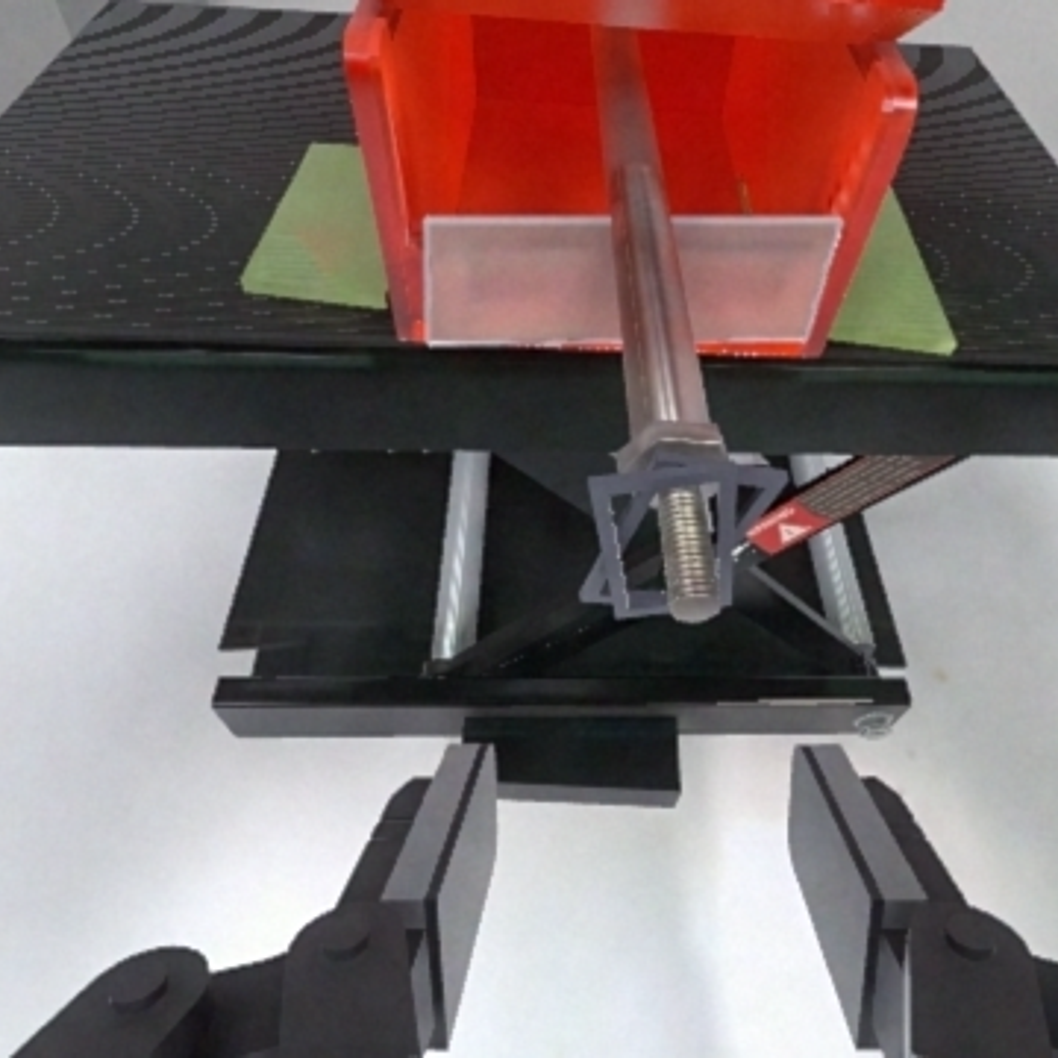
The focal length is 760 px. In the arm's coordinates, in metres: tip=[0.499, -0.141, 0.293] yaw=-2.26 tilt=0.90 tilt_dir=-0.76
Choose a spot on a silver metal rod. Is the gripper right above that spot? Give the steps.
Silver metal rod: at (668, 333)
Where the gripper would land: (567, 995)
Offset right in the image ≈ 0.000 m
Offset up in the image ≈ 0.067 m
Image right, in the arm's axes = (cos(yaw), sin(yaw)) = (cos(-2.26), sin(-2.26)) = (-0.636, -0.772)
Image up, in the arm's axes = (-sin(yaw), cos(yaw)) = (0.772, -0.636)
Move = offset right × image right + offset up × image up = 0.000 × (-0.636, -0.772) + 0.067 × (0.772, -0.636) = (0.052, -0.043) m
Goal = tip + move = (0.499, -0.141) + (0.052, -0.043) = (0.551, -0.184) m
Distance to move = √(0.052² + (-0.043)²) = 0.067 m
Lined up (within 0.02 m)? 0.067 ≥ 0.02, so no
